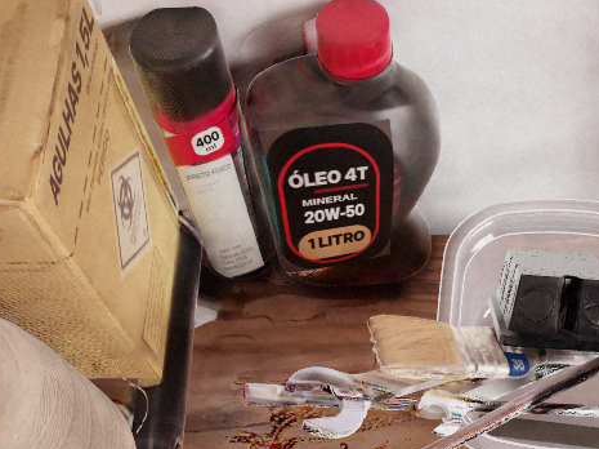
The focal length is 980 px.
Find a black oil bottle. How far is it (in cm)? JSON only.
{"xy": [379, 165], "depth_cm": 61.0}
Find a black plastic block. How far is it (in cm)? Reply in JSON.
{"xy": [536, 309], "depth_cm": 59.0}
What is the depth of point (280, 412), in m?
0.712
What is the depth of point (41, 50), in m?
0.484
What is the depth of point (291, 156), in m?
0.607
